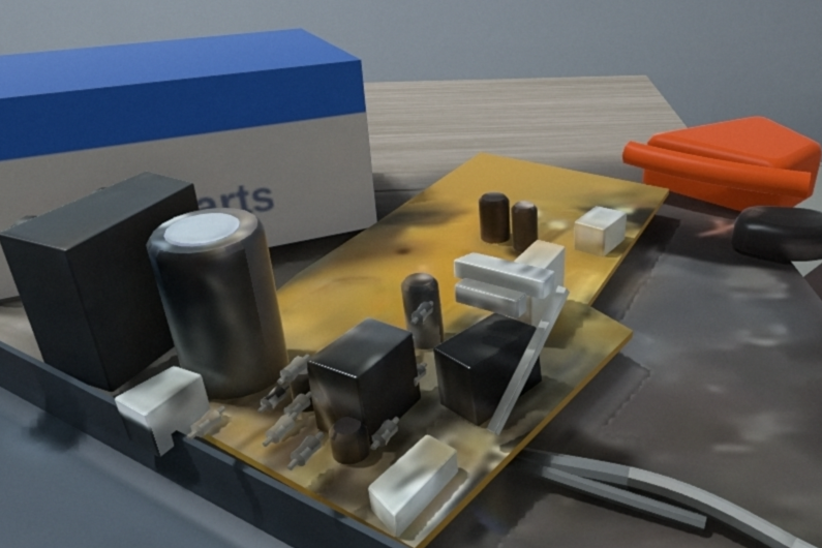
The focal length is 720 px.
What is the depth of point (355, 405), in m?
0.106
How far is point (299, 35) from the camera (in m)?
0.206
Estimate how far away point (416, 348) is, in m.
0.132
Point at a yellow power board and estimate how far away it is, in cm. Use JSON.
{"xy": [358, 339], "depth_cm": 11.1}
